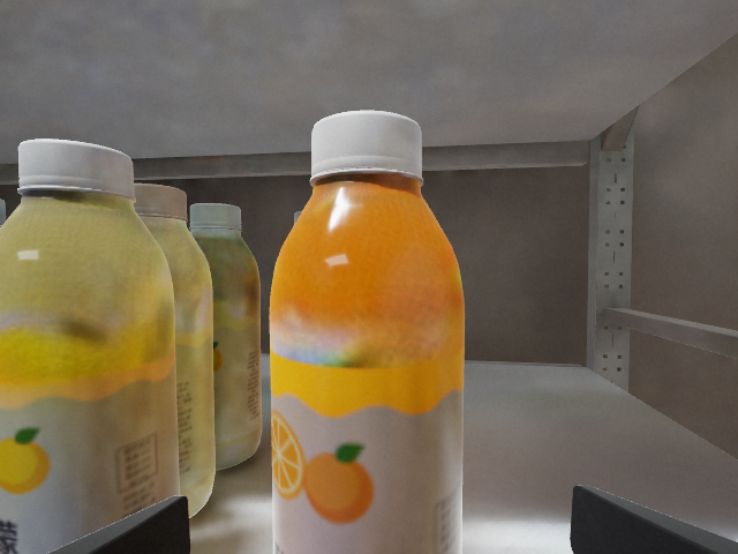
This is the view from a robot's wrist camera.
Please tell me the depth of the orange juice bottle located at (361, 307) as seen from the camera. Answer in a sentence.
The orange juice bottle located at (361, 307) has a depth from the camera of 101mm.
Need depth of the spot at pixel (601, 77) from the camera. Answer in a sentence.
From the look of it, the spot at pixel (601, 77) is 375mm from the camera.
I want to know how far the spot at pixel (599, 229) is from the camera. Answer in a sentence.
The spot at pixel (599, 229) appears at a camera distance of 544mm.
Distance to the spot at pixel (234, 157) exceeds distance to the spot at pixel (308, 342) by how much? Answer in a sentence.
Relative to the spot at pixel (308, 342), the spot at pixel (234, 157) is further back by 535mm.
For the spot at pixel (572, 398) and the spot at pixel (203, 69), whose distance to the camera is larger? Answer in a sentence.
When the spot at pixel (572, 398) and the spot at pixel (203, 69) are compared by camera distance, the farther is the spot at pixel (572, 398).
